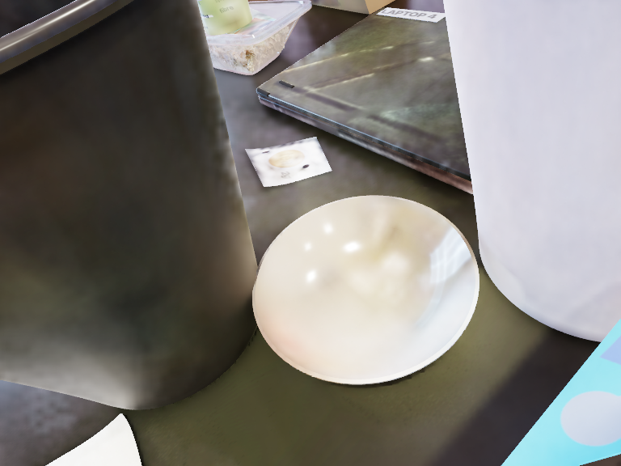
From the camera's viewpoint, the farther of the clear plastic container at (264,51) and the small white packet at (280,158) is the clear plastic container.
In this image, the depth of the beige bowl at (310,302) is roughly 345 mm.
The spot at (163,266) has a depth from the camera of 209 mm.
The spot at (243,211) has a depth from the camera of 293 mm.
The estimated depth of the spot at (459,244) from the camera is 310 mm.
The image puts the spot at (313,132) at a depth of 537 mm.
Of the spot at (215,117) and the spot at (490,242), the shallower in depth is the spot at (215,117).
